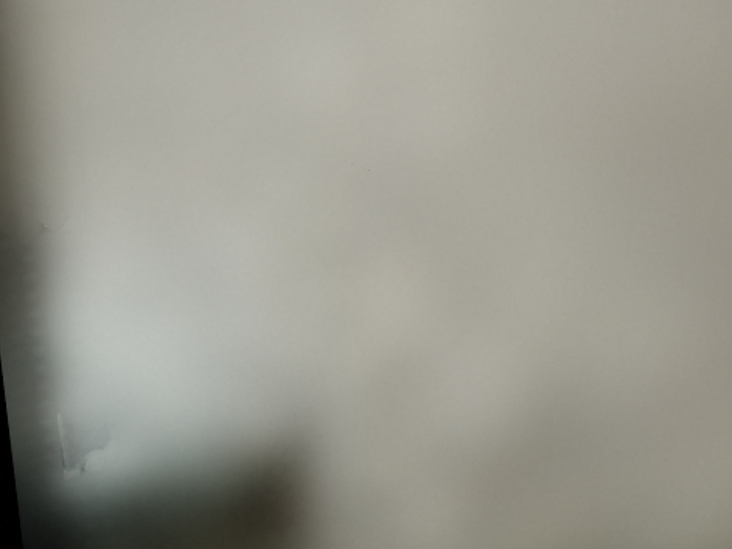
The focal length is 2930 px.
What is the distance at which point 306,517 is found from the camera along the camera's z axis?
3.690 meters

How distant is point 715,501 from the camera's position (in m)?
3.890

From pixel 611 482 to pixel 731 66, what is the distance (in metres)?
0.582

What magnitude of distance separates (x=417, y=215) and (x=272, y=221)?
0.184 metres

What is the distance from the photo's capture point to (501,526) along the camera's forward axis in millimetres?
3793

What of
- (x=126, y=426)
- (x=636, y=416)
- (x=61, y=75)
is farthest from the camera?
(x=636, y=416)

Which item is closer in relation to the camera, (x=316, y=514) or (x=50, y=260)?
(x=50, y=260)

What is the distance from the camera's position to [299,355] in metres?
3.588

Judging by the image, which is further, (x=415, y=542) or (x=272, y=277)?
(x=415, y=542)

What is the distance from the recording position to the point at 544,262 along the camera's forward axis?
143.58 inches

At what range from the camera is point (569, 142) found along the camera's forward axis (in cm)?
358.7

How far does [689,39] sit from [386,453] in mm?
641

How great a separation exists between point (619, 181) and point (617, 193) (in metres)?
0.017

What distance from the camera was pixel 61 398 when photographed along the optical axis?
350.6 centimetres

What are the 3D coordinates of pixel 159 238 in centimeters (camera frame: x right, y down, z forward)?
(-24.5, -4.2, 345.9)

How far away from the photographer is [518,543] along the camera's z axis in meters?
3.814

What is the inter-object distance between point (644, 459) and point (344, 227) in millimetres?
569

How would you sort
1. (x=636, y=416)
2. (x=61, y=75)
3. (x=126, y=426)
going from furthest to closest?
1. (x=636, y=416)
2. (x=126, y=426)
3. (x=61, y=75)

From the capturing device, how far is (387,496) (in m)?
3.717

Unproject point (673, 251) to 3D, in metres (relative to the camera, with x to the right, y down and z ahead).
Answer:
(0.389, -0.029, 3.702)

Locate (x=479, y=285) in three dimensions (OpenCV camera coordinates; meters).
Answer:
(0.141, 0.014, 3.630)

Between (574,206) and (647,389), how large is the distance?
11.69 inches

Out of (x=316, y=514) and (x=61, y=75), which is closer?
(x=61, y=75)
